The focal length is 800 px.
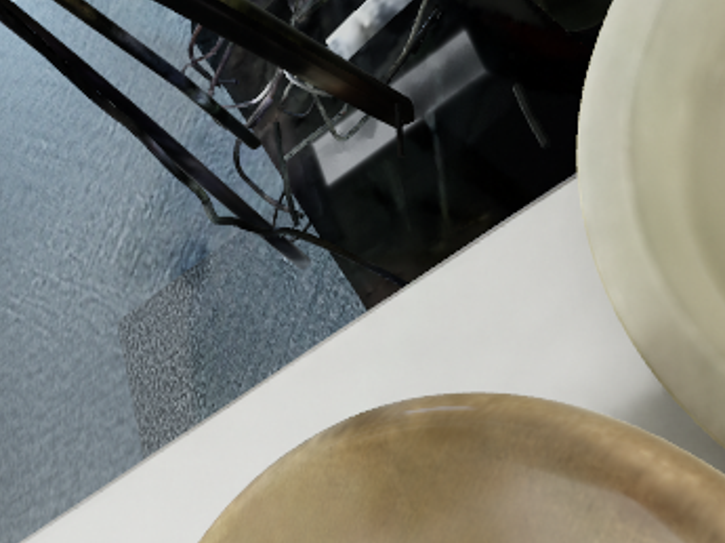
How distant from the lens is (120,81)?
1634 mm

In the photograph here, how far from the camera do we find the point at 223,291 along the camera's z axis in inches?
53.01

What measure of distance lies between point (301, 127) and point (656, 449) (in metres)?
0.659

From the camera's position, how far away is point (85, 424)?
1475mm

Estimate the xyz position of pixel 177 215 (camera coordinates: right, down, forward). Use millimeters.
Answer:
(-314, -99, 1452)

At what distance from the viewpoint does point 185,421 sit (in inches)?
52.54

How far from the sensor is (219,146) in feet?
4.681

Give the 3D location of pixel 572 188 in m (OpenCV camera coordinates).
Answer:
(0.057, -0.023, 0.212)

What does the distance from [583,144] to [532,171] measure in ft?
1.439

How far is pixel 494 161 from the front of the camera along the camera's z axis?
2.037ft

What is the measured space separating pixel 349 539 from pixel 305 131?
627 mm

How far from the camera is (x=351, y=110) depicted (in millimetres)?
720

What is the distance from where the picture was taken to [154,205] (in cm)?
149.4

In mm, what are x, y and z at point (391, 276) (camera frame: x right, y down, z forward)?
(24, 4, 619)

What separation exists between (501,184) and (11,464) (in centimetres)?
126.8

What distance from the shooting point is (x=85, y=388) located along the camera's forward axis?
4.908 ft

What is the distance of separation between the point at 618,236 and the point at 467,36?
0.536 meters
